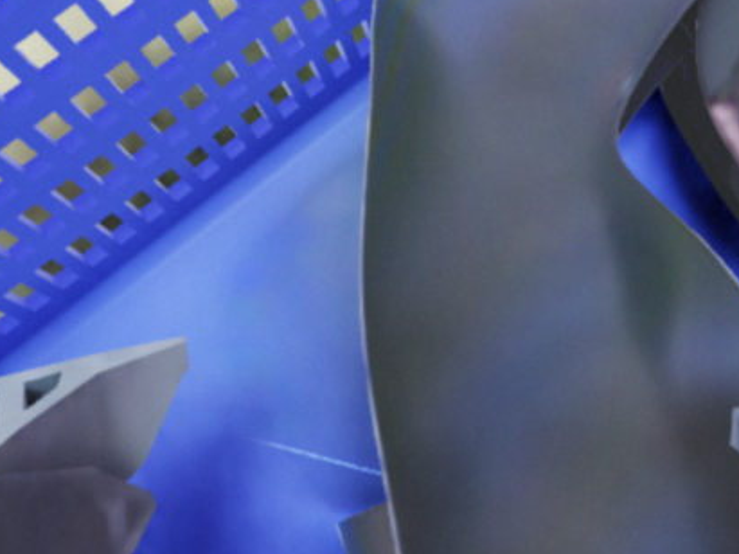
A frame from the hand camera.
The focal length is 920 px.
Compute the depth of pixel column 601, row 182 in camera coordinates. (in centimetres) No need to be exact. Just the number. 16
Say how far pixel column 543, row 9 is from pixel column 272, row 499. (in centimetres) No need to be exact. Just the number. 12
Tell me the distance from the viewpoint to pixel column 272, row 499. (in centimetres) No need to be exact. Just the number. 21
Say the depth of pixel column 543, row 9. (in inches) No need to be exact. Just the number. 6
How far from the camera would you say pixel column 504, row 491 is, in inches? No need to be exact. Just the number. 7
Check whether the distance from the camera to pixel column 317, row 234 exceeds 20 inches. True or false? false
